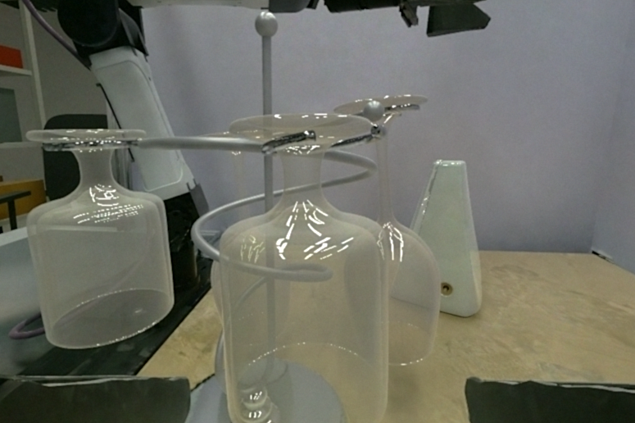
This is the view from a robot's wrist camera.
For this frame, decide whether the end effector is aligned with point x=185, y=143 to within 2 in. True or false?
False
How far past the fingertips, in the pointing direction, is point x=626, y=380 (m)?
0.184 m
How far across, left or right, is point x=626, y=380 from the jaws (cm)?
30.2 cm to the right
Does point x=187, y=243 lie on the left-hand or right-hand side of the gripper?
Left
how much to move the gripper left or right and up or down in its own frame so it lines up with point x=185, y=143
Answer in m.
0.062 m to the left / 0.066 m up
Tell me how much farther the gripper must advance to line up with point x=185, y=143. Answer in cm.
6.2 cm
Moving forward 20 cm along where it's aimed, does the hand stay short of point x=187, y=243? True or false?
True
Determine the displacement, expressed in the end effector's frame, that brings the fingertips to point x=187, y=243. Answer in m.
0.191 m to the left / 0.099 m down / 0.359 m forward
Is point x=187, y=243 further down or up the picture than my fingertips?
Up
